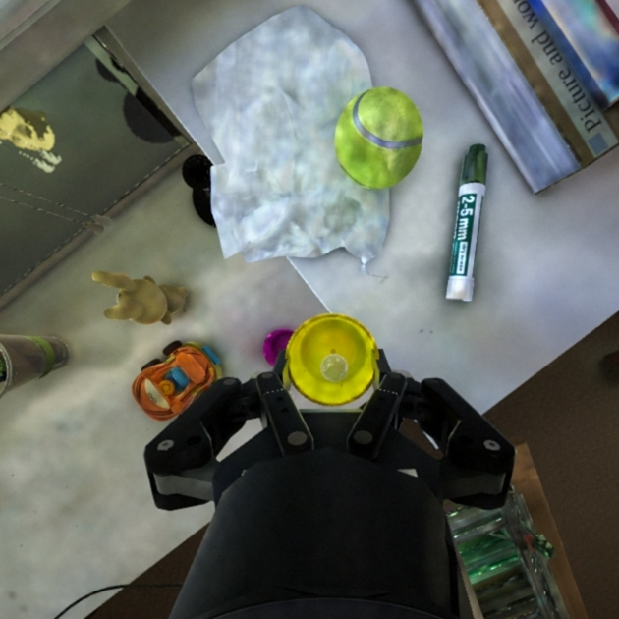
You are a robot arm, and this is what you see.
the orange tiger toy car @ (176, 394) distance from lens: 0.460 m
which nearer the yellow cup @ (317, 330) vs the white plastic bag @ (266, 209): the yellow cup
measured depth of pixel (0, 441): 0.518 m
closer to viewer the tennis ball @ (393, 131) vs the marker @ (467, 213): the tennis ball
